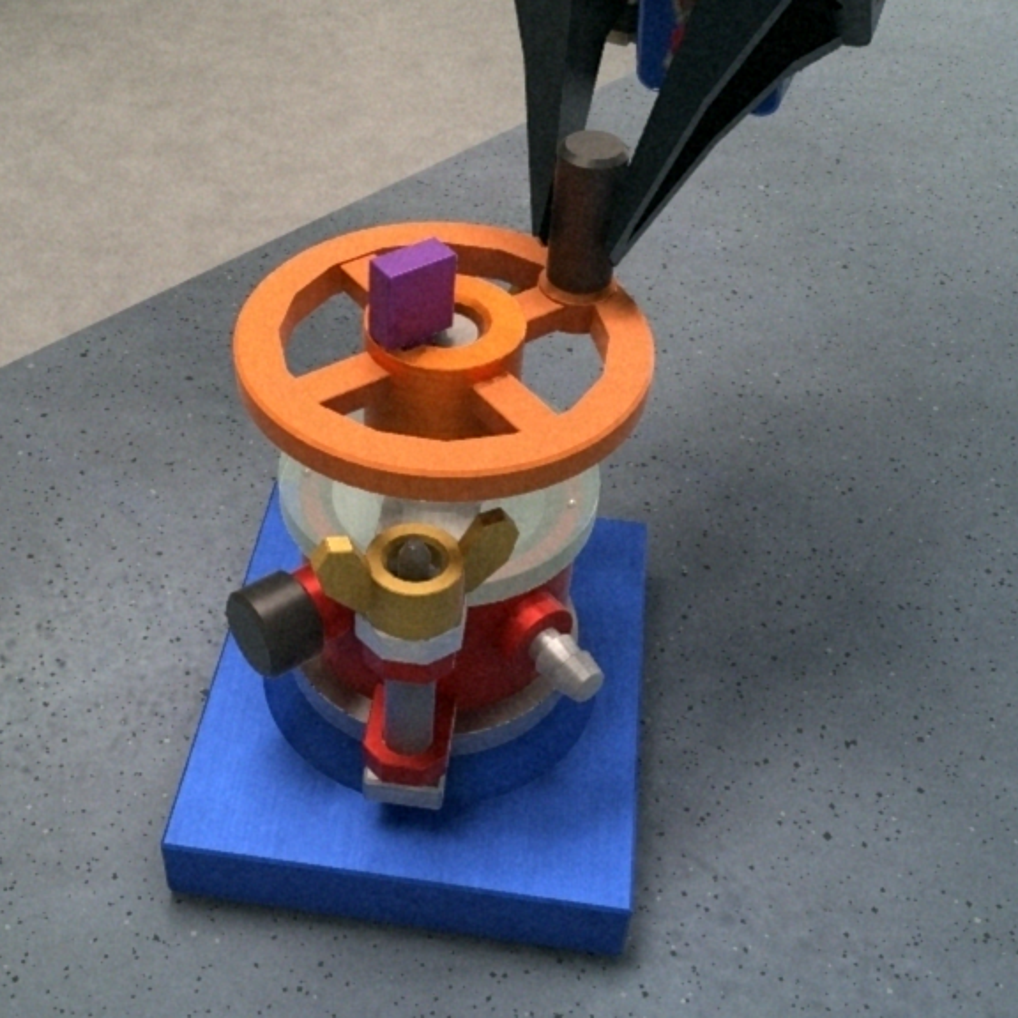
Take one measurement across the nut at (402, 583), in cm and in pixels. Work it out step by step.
Actual size ≈ 4.0 cm
Opposite edges: (327, 597), (501, 566)
Size in pixels = √((501 − 327)² + (597 − 566)²) = 177 px
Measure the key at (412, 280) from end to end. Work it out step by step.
Actual size ≈ 2.3 cm
Opposite edges: (412, 243), (412, 348)
Size in pixels = 348 − 243 = 105 px
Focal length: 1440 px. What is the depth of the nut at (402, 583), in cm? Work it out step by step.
Distance = focal length × actual size ÷ size in pixels = 1440 × 4.0 ÷ 177 = 32.5 cm
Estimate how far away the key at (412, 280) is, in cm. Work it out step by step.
Distance = focal length × actual size ÷ size in pixels = 1440 × 2.3 ÷ 105 = 31.5 cm
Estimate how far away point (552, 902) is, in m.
0.356
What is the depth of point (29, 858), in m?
0.390
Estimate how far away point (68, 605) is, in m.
0.457
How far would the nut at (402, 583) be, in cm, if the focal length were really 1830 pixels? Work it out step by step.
Distance = focal length × actual size ÷ size in pixels = 1830 × 4.0 ÷ 177 = 41.4 cm
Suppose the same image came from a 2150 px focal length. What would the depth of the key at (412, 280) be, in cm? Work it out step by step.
Distance = focal length × actual size ÷ size in pixels = 2150 × 2.3 ÷ 105 = 47.1 cm
